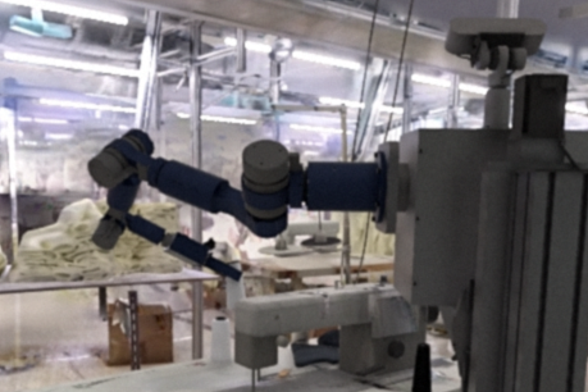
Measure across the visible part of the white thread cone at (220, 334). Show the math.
Physical size ~ 11.8 cm
Endpoints: (220, 316), (220, 362)
Apparent size = 362 - 316 = 46 px
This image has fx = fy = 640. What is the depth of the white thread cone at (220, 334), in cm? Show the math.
Depth = focal length * physical size / apparent size = 640 * 11.8 / 46 = 164.2 cm
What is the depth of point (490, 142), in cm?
93.3
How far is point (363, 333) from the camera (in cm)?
151.4
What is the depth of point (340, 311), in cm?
144.6
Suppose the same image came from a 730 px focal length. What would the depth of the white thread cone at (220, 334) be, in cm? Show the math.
Depth = focal length * physical size / apparent size = 730 * 11.8 / 46 = 187.3 cm
